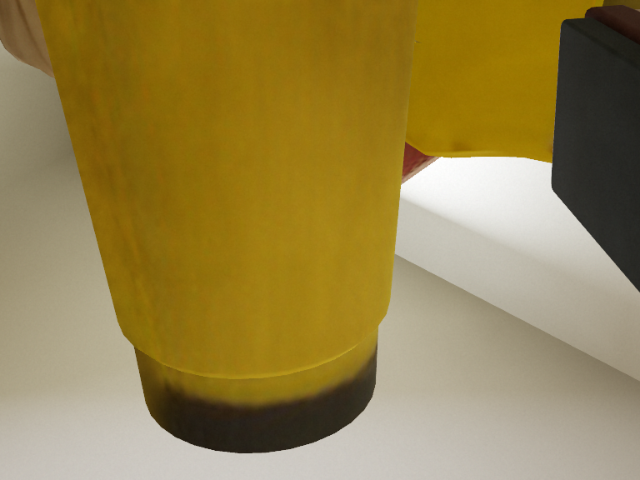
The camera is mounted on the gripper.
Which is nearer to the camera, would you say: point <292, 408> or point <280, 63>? point <280, 63>
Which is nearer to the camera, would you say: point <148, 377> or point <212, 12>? point <212, 12>
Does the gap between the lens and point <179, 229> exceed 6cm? yes
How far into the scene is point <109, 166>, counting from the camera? 10.1cm
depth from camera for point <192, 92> 9.2cm
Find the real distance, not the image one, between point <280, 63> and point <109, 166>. 2.3cm
